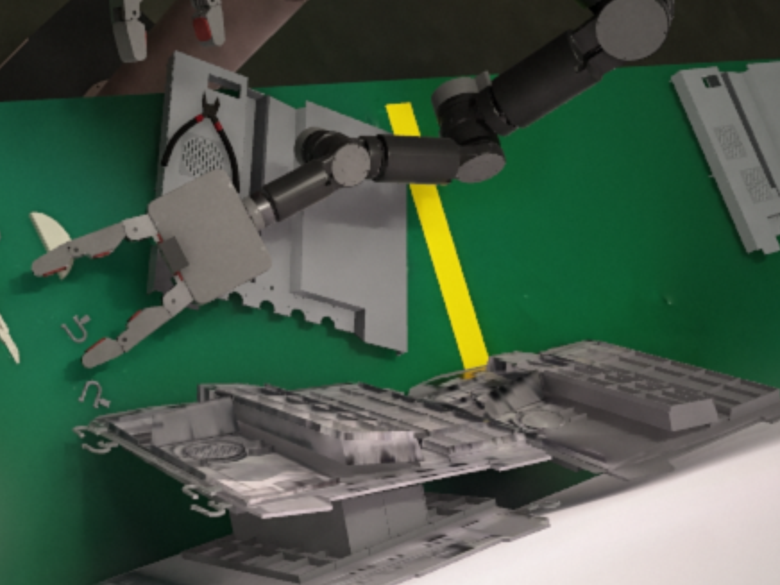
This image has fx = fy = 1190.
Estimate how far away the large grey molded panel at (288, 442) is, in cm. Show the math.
Actual size: about 46.4 cm
Endpoints: (130, 445), (527, 440)
Size in the image = sqrt((527 - 130)^2 + (445 - 440)^2) = 397 px
Depth = focal length * actual size / size in the image = 1190 * 46.4 / 397 = 139.1 cm
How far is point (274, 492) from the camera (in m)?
1.216
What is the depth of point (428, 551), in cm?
129.0
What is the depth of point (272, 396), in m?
1.434
